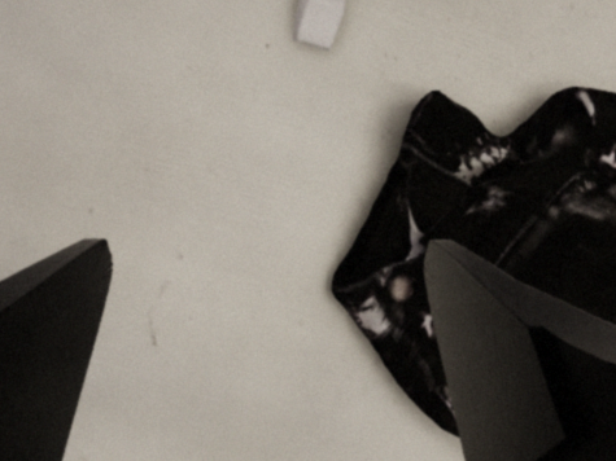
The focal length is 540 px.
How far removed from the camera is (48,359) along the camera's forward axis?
0.114 metres

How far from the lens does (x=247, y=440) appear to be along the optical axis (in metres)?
0.361

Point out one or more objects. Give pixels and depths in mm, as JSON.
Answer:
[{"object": "clothes rack", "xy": [313, 4], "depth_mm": 357}]

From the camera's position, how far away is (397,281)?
0.362 meters

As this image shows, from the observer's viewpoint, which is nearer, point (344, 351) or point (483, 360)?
point (483, 360)

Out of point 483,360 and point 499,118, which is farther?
point 499,118

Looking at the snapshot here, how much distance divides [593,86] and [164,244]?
367 mm

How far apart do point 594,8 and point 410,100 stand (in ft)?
0.627

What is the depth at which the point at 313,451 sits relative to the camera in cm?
37.4

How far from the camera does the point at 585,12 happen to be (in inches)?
17.57

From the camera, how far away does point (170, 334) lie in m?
0.348

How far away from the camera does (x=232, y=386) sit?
0.359m

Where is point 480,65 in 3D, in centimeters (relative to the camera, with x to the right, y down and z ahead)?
(13.3, -12.8, 41.7)

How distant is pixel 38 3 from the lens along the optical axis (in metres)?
0.327

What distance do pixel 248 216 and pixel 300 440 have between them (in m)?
0.158

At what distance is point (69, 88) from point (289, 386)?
0.242 metres

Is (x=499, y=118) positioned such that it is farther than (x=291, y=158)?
Yes

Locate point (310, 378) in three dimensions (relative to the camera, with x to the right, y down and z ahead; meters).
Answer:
(0.002, 0.103, 0.374)
